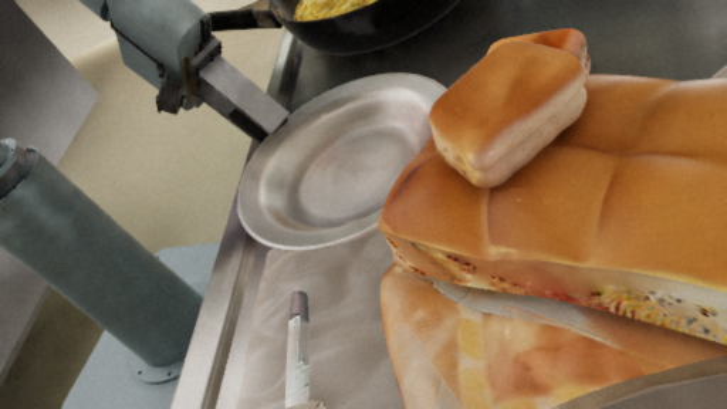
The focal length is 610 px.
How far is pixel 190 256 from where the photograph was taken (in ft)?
4.984

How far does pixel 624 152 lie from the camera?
0.337m

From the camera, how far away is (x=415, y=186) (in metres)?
0.378

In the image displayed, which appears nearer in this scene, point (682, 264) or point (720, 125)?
point (682, 264)

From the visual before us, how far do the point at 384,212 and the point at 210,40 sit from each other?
28.6 centimetres

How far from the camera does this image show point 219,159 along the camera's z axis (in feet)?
8.056

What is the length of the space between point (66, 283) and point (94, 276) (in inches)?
1.95

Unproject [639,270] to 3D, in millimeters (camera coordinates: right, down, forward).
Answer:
(127, 30, 279)

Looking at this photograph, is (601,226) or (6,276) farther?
(6,276)

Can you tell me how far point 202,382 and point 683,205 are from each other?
35.0cm

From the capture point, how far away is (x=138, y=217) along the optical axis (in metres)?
2.421

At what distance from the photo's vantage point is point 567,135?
360 mm

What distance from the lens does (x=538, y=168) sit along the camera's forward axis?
0.341 m

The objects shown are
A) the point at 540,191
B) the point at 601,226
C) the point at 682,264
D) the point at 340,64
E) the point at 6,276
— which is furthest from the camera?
the point at 6,276

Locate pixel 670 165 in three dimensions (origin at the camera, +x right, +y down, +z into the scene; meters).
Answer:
(0.156, -0.020, 0.308)

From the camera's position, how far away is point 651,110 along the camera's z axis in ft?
1.143

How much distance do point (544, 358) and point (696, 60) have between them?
29.5cm
